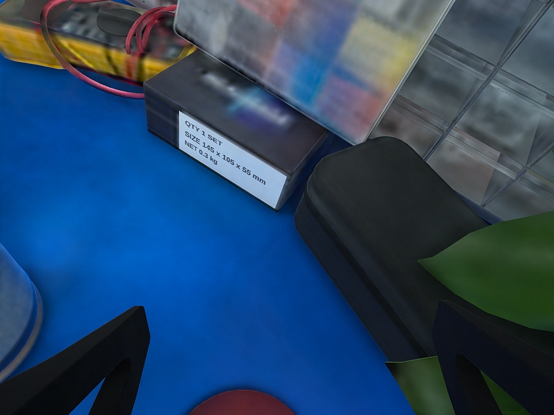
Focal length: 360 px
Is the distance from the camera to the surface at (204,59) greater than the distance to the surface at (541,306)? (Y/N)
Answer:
Y
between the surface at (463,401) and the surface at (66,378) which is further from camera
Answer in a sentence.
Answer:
That would be the surface at (463,401).
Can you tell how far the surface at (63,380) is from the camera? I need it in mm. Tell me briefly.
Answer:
72 millimetres.
